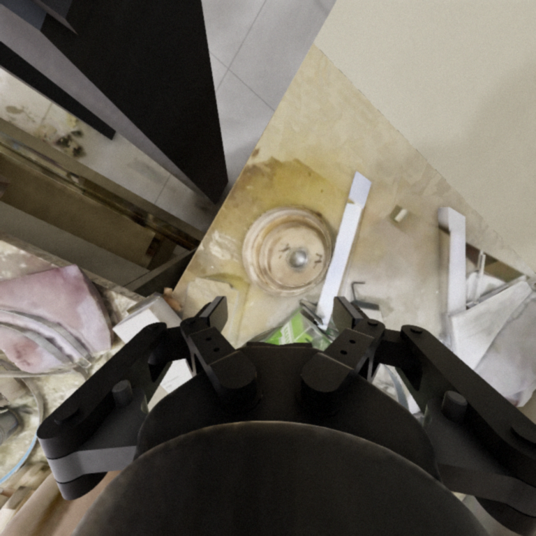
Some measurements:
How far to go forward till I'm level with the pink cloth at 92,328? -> 0.055 m.
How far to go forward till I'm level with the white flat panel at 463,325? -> 0.091 m.
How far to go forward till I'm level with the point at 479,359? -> 0.098 m.
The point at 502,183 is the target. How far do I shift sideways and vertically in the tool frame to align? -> Right by 0.280 m and up by 0.114 m.
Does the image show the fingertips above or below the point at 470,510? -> Above.
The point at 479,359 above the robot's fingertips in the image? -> No.
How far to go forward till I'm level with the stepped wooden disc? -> 0.026 m.
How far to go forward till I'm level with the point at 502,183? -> 0.124 m.
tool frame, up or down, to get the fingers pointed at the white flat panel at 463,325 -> Down.
